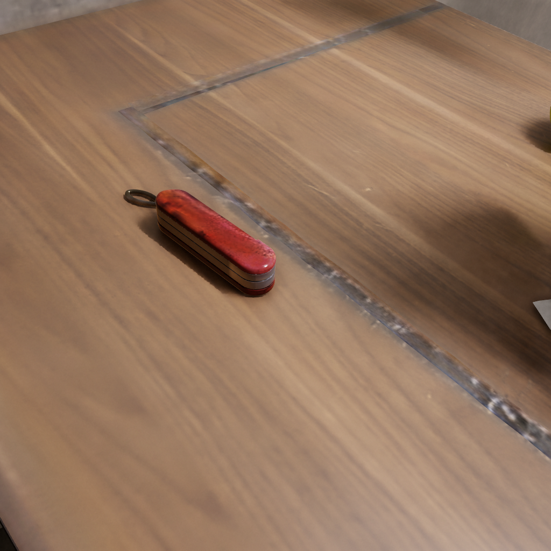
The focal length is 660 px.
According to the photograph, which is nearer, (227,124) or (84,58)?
(227,124)

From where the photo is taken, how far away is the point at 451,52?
2.503 feet

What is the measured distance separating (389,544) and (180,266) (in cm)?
23.9

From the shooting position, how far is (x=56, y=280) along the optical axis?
0.465 m

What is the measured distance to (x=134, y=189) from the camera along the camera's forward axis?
537 millimetres

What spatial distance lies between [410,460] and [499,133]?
38.4cm

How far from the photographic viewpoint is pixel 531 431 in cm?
39.5

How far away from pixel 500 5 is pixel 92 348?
4.094 feet

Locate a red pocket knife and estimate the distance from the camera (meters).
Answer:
(203, 235), 0.466 meters

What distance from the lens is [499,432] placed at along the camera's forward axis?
0.394 metres

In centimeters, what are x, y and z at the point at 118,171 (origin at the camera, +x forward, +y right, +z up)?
(56.1, -13.3, 8.8)

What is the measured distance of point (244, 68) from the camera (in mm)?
708

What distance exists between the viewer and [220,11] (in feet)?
2.664

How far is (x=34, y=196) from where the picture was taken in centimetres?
53.1

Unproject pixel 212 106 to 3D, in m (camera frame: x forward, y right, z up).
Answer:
(0.647, -0.062, 0.165)

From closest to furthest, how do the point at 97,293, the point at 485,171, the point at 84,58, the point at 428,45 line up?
the point at 97,293 < the point at 485,171 < the point at 84,58 < the point at 428,45

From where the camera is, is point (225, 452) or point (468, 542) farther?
point (225, 452)

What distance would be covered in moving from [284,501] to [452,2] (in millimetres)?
1136
